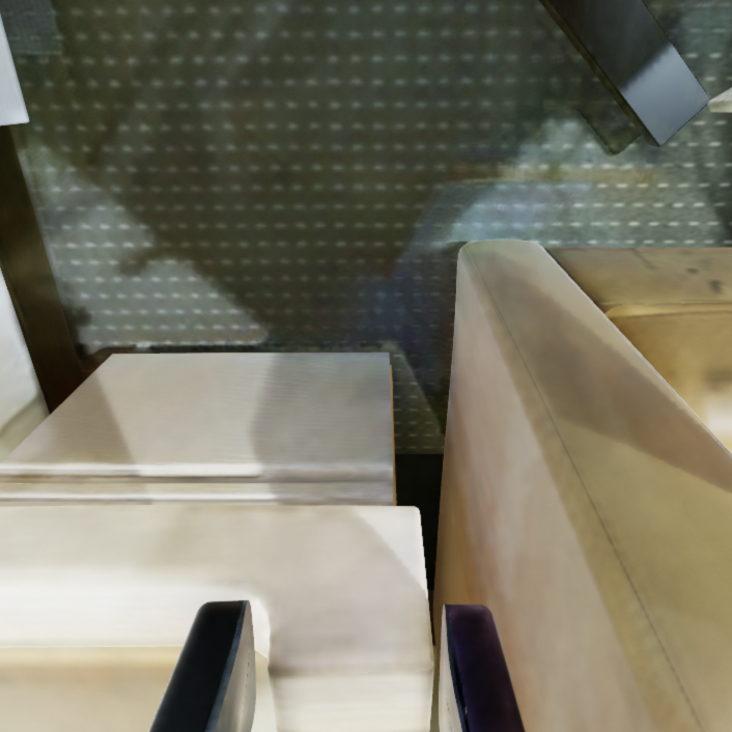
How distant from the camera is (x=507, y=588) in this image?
0.410m

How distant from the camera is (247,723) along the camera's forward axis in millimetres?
81

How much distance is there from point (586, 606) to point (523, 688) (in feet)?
0.519

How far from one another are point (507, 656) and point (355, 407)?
0.970 feet

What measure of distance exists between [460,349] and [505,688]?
62.7cm

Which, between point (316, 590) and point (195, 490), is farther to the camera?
point (195, 490)

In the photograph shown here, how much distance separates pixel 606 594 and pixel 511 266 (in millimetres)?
402

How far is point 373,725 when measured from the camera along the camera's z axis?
0.292 ft

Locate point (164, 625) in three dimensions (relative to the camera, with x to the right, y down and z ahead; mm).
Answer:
(-37, 48, 102)

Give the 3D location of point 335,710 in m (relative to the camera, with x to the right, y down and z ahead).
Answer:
(-0.005, 0.055, 0.087)

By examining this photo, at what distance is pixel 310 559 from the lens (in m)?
0.101

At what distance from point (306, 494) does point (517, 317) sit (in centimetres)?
23.9

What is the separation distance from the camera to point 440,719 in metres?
0.083

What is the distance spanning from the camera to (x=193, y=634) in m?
0.074

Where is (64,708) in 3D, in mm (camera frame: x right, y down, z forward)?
(-67, 77, 124)

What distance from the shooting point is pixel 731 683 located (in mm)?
178

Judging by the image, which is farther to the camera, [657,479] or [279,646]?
[657,479]

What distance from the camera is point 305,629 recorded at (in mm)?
88

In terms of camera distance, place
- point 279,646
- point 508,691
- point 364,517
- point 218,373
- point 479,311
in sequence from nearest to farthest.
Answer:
point 508,691, point 279,646, point 364,517, point 479,311, point 218,373

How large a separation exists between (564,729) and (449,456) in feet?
1.642

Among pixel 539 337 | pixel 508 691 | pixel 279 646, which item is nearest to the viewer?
pixel 508 691

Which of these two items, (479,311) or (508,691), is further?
(479,311)

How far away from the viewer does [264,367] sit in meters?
0.711
